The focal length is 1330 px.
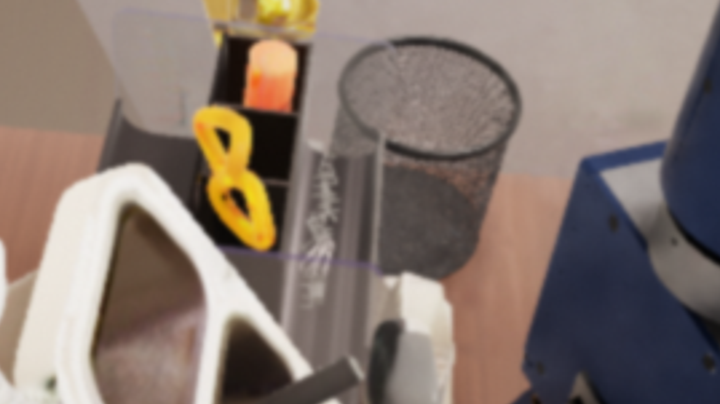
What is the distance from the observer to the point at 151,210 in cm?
44.3

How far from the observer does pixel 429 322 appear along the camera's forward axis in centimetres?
62.5

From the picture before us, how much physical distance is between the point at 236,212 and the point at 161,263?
61mm

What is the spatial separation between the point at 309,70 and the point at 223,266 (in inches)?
4.73

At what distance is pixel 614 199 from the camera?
307mm

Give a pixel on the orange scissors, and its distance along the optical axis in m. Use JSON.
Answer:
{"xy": [228, 164], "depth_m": 0.483}

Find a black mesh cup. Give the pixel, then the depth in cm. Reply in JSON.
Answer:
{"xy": [426, 258], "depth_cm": 67.0}

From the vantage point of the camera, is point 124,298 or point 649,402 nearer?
point 649,402

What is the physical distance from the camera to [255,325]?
48.5 centimetres

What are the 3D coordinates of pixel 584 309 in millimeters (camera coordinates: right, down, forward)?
(56, 27, 328)

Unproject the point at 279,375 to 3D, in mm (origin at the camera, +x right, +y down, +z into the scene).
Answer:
(-30, 65, 495)

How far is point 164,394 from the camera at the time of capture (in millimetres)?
433

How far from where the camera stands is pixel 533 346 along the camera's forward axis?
36.0 centimetres

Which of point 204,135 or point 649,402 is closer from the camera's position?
point 649,402

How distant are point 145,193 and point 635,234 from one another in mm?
196

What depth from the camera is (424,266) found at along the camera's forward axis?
0.690 metres

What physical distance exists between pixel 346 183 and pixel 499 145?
0.077m

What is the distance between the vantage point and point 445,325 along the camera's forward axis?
615 mm

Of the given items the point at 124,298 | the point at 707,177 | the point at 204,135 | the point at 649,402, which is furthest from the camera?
the point at 204,135
